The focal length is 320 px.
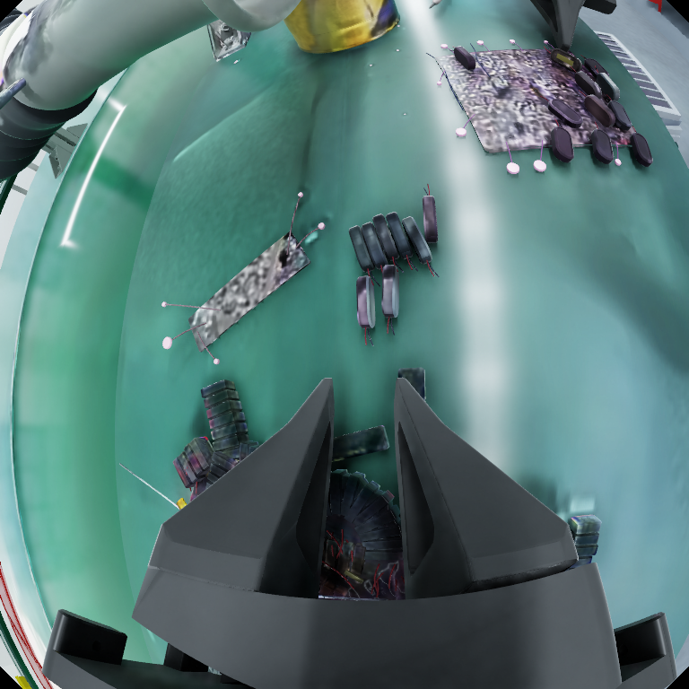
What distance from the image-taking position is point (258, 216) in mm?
166

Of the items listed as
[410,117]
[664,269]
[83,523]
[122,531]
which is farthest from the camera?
[83,523]

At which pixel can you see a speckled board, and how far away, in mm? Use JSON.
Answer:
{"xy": [501, 83], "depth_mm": 129}

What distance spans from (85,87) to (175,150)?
0.143 metres

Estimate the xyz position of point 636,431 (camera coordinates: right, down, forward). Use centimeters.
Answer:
(11.7, 3.5, 8.9)

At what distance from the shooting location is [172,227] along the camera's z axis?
7.57 inches

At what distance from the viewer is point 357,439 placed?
0.401ft

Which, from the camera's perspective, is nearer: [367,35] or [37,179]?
[367,35]

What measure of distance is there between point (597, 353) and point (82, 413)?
340mm

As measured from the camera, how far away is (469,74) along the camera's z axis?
13.6cm

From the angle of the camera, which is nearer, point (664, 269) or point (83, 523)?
point (664, 269)

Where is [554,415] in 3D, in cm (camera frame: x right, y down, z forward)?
(8.0, 2.7, 10.4)

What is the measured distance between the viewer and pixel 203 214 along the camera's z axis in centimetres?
18.3

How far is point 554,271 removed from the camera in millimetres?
112

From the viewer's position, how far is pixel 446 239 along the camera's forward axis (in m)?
0.129

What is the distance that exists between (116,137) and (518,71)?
0.451 m

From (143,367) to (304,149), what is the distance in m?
0.165

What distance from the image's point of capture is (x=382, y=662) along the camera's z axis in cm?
2.7
